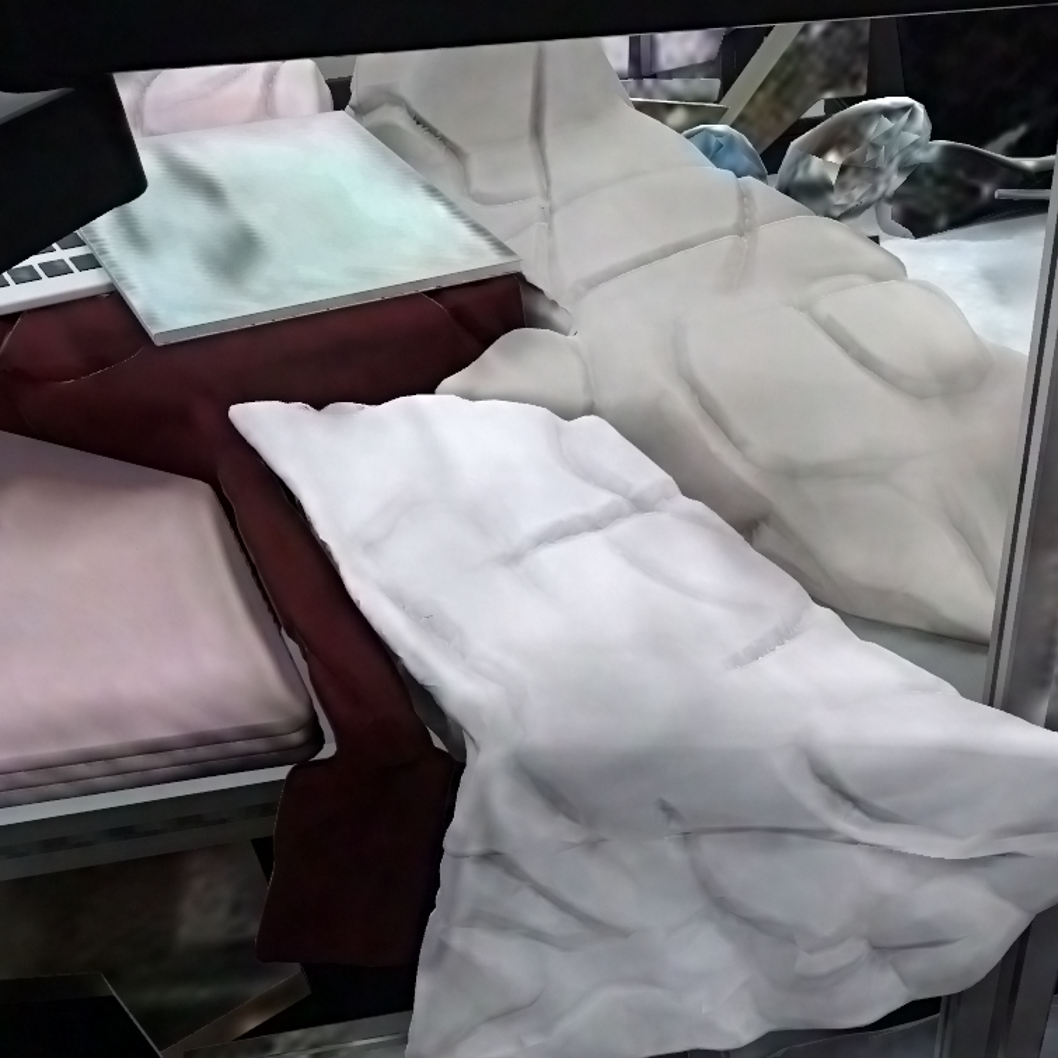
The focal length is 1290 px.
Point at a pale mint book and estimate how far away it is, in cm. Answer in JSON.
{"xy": [194, 261], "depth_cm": 78.6}
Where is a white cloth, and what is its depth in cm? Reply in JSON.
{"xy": [842, 830], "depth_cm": 60.4}
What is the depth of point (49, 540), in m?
0.683
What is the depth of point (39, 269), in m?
0.787
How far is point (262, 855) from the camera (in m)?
1.147
